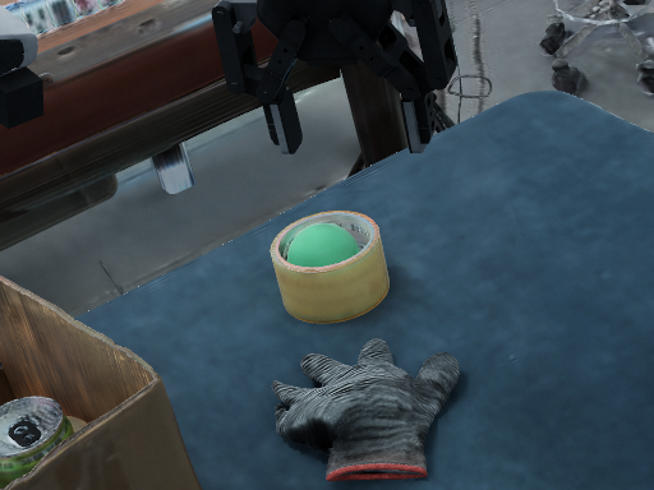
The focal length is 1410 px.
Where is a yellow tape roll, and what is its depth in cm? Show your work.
Pixel: (322, 289)
Edge pixels: (277, 280), (384, 254)
Span in the image = √((384 − 277)² + (280 − 254)²) = 110 px
Real span ≈ 8.9 cm
Distance from the camera = focal length × real span ÷ span in the image = 1410 × 8.9 ÷ 110 = 114.1 cm
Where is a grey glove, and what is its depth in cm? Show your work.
Pixel: (365, 415)
Edge pixels: (274, 411), (443, 407)
Span in the image = √((443 − 274)² + (411 − 407)²) = 169 px
Real span ≈ 12.6 cm
Distance from the camera = focal length × real span ÷ span in the image = 1410 × 12.6 ÷ 169 = 105.1 cm
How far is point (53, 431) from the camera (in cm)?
83.8
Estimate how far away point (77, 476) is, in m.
0.83
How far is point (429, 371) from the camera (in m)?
1.04
